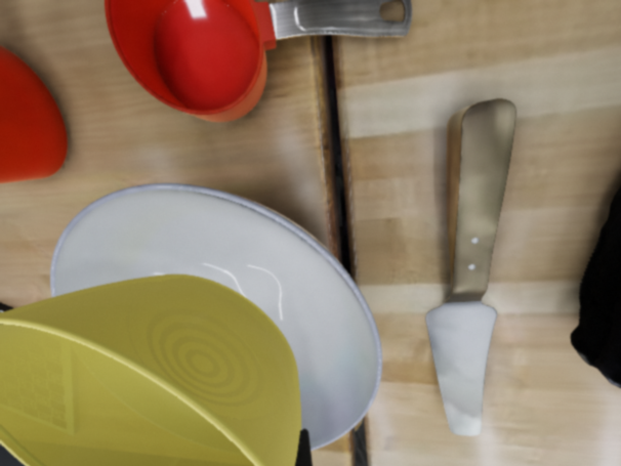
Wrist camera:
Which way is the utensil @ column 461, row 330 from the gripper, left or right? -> Relative to the end effector, the utensil falls on the right.
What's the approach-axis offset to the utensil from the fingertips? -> Projected onto the approach axis, the distance from the fingertips to the utensil comes to 103 mm.
